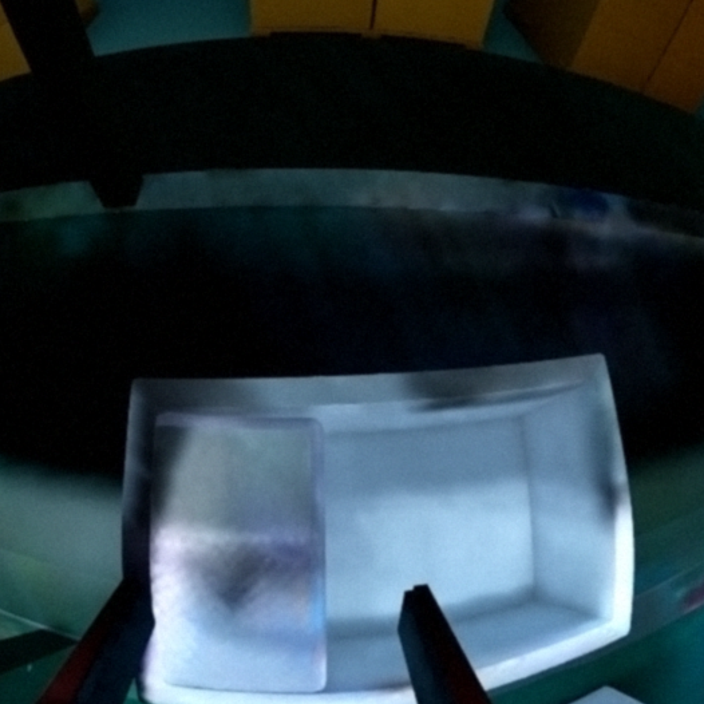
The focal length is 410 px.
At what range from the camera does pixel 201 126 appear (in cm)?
39.1

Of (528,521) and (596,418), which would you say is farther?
(528,521)

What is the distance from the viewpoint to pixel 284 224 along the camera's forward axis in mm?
355

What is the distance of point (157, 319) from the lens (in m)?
0.311

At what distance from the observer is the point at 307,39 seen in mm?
477

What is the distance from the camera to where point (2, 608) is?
0.206 meters

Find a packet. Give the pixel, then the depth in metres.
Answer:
[272, 624], 0.157 metres

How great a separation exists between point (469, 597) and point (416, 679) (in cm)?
19.6

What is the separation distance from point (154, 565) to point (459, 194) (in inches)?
15.74

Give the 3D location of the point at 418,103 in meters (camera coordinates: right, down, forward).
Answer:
(0.090, -0.301, 0.439)

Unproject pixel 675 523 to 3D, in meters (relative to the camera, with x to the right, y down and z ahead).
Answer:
(0.319, 0.177, 0.296)

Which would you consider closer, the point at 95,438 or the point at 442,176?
the point at 95,438

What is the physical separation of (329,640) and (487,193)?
0.420 m

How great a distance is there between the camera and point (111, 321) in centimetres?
30.5

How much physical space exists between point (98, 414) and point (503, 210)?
0.421m

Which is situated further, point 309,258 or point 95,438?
point 309,258

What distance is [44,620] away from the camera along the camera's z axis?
213 millimetres

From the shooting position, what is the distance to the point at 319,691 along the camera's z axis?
150mm
